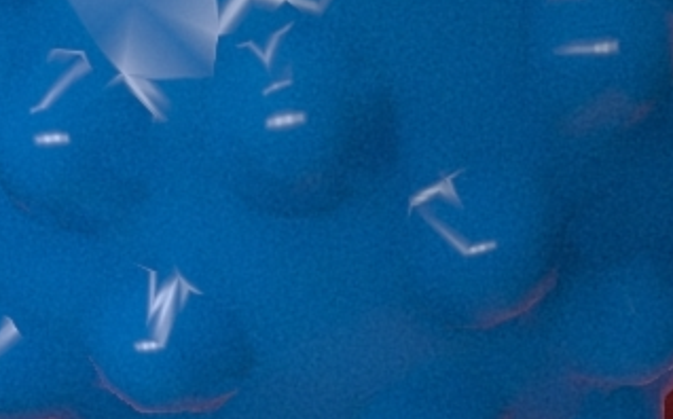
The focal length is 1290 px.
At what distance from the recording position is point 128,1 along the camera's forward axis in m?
0.050

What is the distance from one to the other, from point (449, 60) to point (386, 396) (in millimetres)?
15

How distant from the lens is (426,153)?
0.166 feet

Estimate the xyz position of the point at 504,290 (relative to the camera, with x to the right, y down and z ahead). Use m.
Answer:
(0.007, 0.003, 0.050)

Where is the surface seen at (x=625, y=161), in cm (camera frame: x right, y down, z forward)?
(1.2, -0.2, 5.3)

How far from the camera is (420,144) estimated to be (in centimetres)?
5.0

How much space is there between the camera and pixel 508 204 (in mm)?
50

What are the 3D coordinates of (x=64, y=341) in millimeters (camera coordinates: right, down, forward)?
(-12, 6, 57)

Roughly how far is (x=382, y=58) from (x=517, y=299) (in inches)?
0.43

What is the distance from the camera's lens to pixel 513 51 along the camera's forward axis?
0.165ft

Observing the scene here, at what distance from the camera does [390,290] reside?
0.173 ft

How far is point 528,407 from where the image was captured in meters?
0.059

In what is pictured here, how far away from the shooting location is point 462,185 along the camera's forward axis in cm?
5.1

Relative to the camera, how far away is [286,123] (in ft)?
0.155

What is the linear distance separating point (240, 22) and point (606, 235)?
0.018 meters
